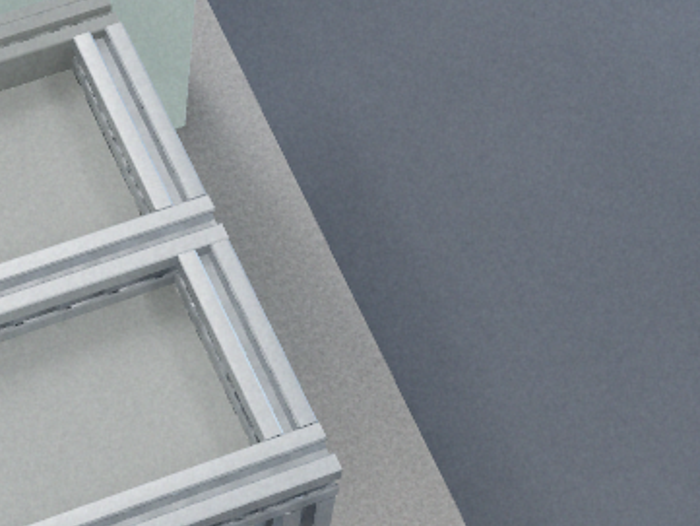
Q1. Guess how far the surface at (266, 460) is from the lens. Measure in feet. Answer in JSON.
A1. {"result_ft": 7}

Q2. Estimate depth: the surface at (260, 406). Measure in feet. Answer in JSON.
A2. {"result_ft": 7}

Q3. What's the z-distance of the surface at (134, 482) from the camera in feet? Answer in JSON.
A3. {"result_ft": 7}

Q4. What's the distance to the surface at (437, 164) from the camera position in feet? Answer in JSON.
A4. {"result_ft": 9}

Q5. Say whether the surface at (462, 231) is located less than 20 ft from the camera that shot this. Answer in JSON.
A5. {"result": true}

